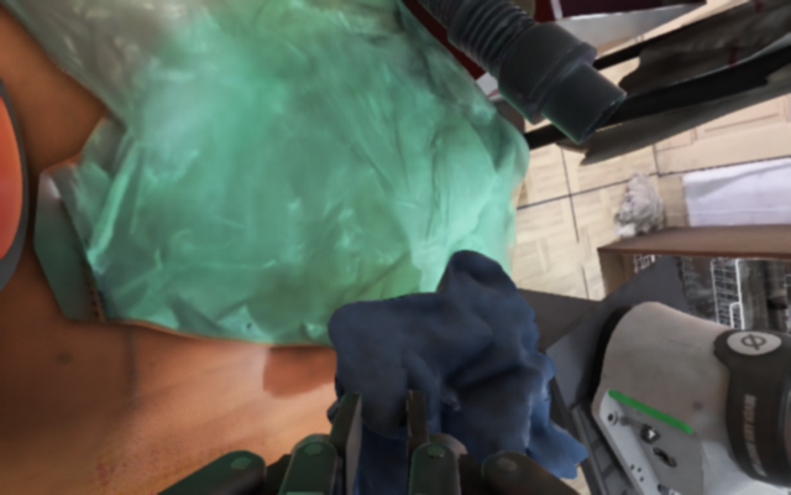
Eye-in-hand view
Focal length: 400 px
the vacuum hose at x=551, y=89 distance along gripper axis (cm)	11
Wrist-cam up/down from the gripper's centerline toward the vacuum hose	up
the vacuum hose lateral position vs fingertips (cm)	right: 10
